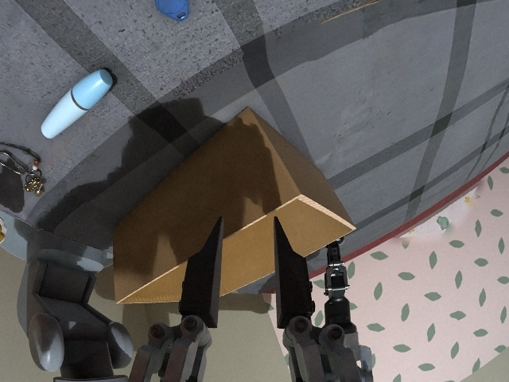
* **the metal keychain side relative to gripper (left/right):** left
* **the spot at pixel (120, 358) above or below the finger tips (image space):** below
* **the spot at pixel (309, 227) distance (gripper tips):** 278 millimetres
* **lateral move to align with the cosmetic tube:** left: 162 millimetres
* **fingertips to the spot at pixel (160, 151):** 179 millimetres
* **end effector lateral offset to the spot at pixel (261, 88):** right: 10 millimetres
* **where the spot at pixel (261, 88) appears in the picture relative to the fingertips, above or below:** above
